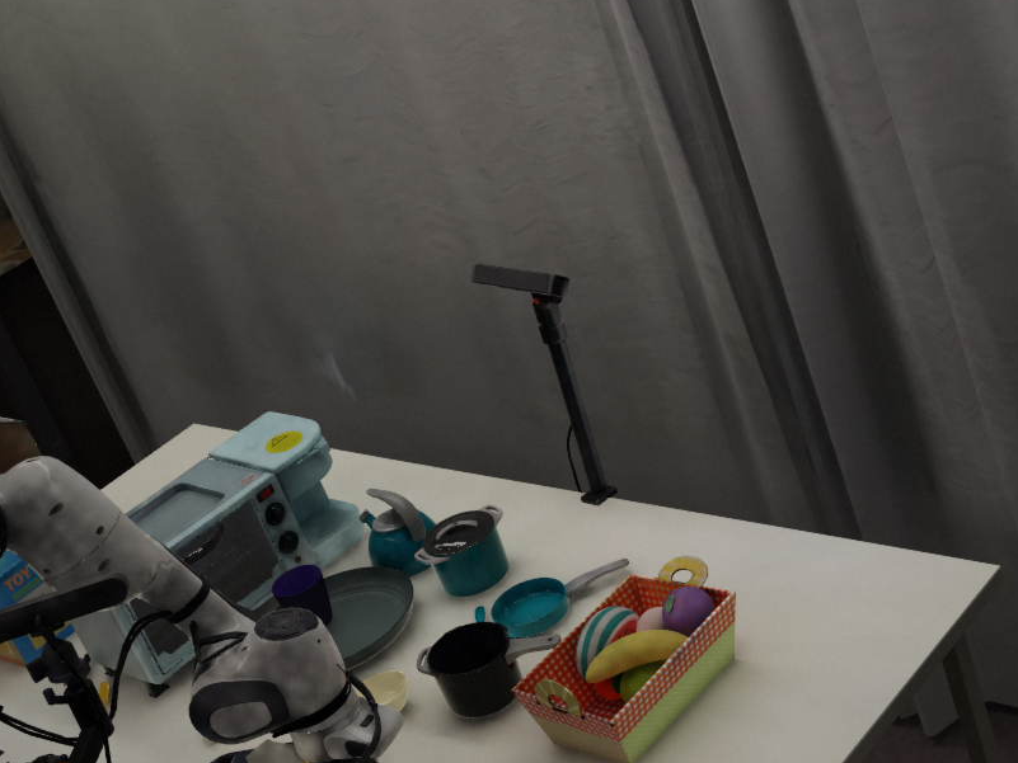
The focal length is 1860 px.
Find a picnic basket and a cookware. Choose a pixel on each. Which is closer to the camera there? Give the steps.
Picnic basket: at (619, 726), depth ≈ 228.8 cm
Cookware: at (436, 540), depth ≈ 279.7 cm
Comparison: 228.8 < 279.7
Answer: picnic basket
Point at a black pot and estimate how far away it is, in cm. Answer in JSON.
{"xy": [469, 663], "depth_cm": 259.5}
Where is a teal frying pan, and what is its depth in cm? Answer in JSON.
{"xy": [531, 603], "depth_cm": 273.3}
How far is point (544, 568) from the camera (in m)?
2.814
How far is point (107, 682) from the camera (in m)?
2.876
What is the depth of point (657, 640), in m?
2.406
